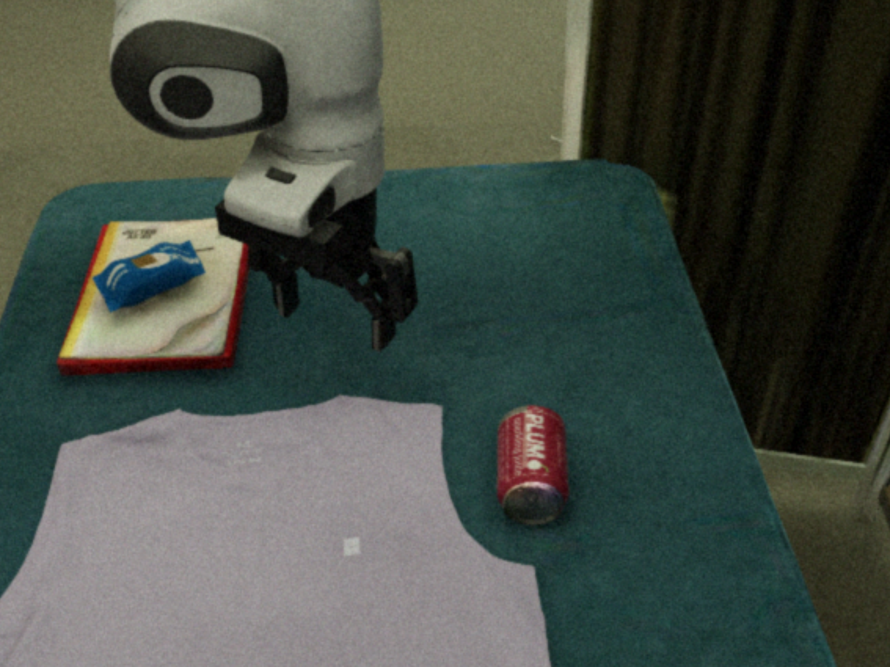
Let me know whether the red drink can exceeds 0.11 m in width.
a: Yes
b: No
b
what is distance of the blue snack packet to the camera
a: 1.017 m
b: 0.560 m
a
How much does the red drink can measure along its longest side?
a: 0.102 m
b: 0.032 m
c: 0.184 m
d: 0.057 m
a
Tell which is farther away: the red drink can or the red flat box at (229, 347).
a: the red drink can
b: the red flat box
b
